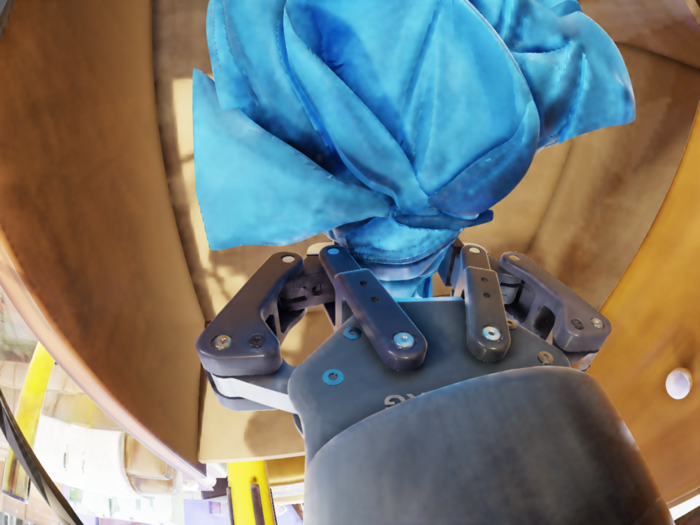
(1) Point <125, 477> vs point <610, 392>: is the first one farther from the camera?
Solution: yep
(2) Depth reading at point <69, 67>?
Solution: about 6.2cm
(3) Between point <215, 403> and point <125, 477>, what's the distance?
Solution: about 126.7cm
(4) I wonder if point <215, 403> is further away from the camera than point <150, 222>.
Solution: yep
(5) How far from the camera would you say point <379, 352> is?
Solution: about 7.7cm
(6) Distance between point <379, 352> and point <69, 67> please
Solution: about 14.1cm
